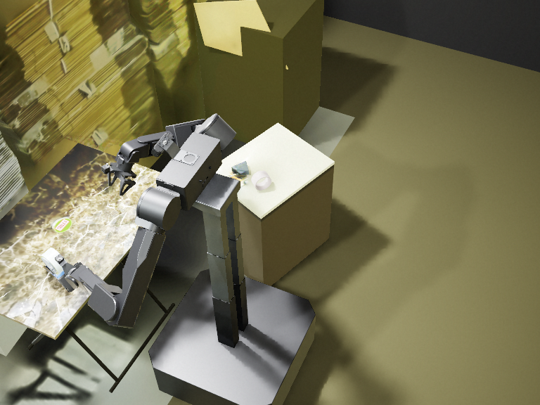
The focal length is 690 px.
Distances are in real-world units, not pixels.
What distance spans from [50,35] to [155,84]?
948 mm

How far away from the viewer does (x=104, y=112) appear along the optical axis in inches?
140.86

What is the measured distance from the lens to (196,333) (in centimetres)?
312.2

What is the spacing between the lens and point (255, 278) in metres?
3.552

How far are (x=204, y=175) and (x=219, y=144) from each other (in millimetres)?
127

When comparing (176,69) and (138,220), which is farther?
(176,69)

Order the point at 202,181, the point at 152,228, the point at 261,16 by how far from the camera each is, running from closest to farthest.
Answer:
the point at 152,228 < the point at 202,181 < the point at 261,16

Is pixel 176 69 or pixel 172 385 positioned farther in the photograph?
pixel 176 69

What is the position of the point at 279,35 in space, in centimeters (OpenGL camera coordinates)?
(5.0, 87.8, -362.9)

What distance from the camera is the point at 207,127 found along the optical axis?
2.477m

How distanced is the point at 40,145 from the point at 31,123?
139 mm

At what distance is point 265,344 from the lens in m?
3.077

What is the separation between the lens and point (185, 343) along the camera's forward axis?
3089 mm

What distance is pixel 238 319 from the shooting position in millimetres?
3066

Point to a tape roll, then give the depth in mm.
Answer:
(263, 183), 3259 mm

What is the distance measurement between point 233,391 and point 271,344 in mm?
278

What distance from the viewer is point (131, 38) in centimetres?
356.9

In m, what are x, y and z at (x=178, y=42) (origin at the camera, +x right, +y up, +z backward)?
(-0.516, 0.900, -3.882)
